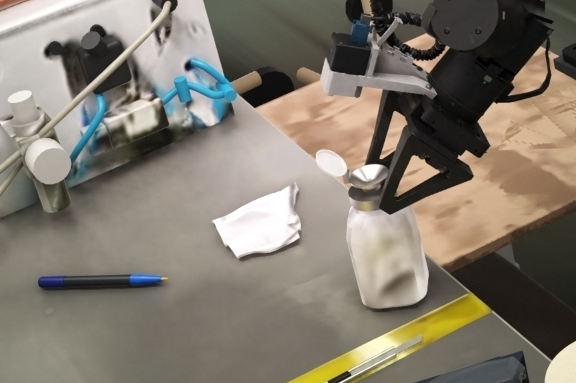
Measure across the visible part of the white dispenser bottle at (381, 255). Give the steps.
True size ≈ 6.5 cm
Opposite edges: (352, 262), (422, 246)
Size in the image = √((422 − 352)² + (262 − 246)²) = 72 px
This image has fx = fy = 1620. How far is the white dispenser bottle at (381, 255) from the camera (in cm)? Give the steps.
Depth = focal length × true size ÷ size in the image = 1620 × 6.5 ÷ 72 = 146.2 cm
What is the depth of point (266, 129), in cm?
175.2
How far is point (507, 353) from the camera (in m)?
1.321
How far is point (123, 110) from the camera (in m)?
1.713
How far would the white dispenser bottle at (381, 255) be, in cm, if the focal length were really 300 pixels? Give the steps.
Depth = focal length × true size ÷ size in the image = 300 × 6.5 ÷ 72 = 27.1 cm
